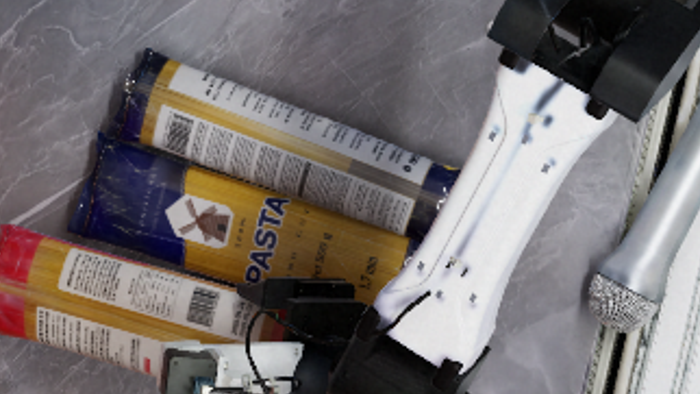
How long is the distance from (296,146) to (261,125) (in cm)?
3.2

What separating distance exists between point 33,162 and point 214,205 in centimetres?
16.6

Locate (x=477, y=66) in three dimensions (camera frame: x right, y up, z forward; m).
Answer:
(0.093, 0.095, 1.209)

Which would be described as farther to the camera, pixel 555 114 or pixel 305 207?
pixel 305 207

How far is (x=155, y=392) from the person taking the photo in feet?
4.142

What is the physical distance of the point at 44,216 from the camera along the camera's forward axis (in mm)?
1286

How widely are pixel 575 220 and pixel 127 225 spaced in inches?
13.19

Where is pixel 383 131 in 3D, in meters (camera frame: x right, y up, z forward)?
(0.025, 0.048, 1.224)

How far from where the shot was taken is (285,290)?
108.5 centimetres

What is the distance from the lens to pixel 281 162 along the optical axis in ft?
3.954

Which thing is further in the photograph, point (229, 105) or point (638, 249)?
point (229, 105)

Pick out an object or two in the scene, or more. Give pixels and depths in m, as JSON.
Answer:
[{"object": "silver microphone", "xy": [640, 284], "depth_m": 1.134}]

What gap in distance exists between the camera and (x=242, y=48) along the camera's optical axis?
1.250 metres

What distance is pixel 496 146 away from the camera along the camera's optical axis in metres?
0.866

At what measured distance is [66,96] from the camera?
128.3 centimetres

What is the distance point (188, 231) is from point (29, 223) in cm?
14.6

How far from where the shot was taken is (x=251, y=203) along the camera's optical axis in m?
1.216

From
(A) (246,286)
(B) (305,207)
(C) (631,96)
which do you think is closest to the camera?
(C) (631,96)
